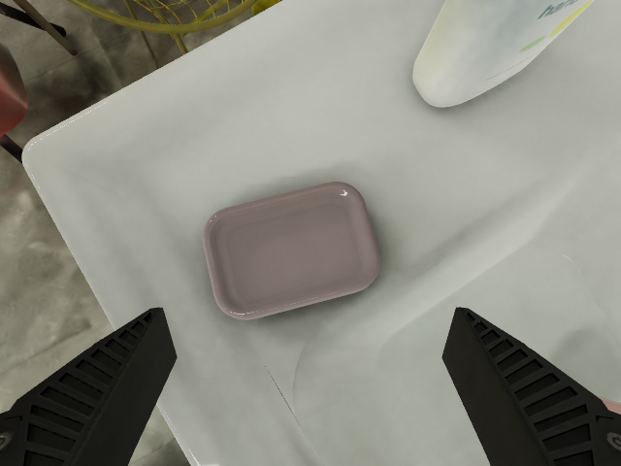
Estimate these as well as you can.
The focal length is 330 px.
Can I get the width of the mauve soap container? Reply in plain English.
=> Approximately 6.5 cm.
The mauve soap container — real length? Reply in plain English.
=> Roughly 9.7 cm.
